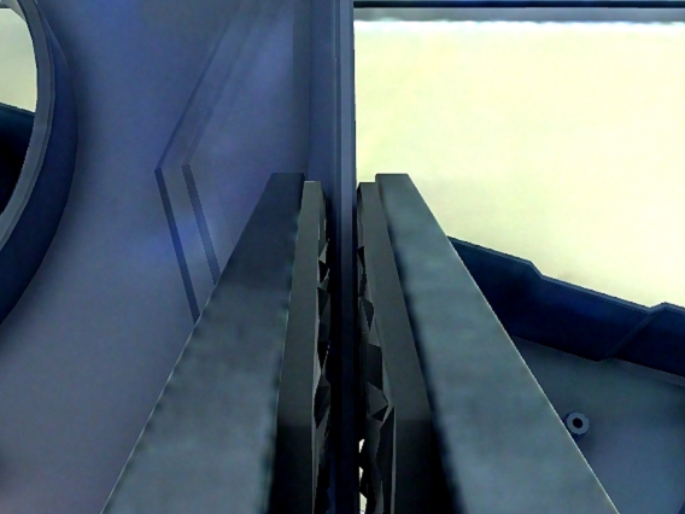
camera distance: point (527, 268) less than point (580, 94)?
Yep
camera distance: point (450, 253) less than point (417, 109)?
Yep
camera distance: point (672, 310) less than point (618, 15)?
Yep
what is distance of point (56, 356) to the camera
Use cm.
It's about 10.6 cm away.
